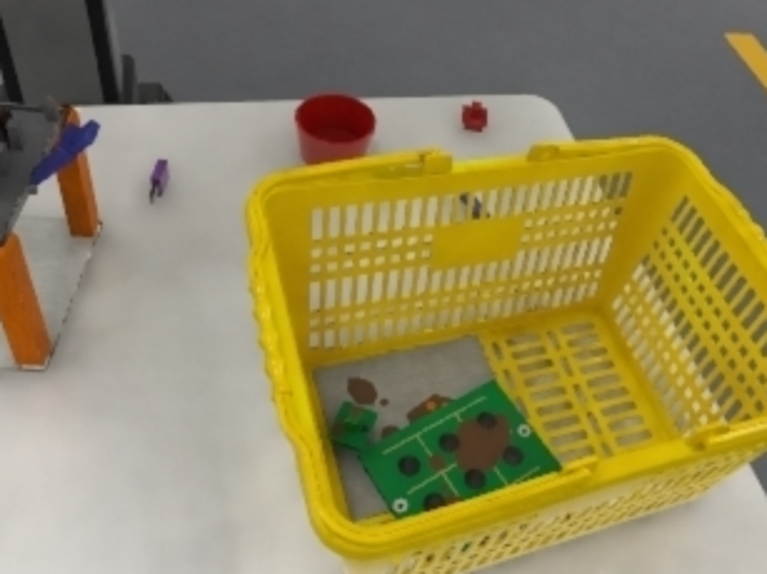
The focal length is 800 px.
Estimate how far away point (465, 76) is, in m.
2.132
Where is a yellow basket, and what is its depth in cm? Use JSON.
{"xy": [276, 285], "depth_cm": 46.9}
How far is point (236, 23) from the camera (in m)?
2.088
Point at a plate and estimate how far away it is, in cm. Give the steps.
Pixel: (408, 378)
Endpoints: (322, 412), (494, 374)
Size in pixels = √((494 − 322)² + (412 − 374)²) = 176 px
Physical size ≈ 14.1 cm
Depth = focal length × physical size / size in pixels = 800 × 14.1 / 176 = 64.1 cm
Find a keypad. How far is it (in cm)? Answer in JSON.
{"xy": [31, 163], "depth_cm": 56.3}
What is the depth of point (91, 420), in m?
0.575
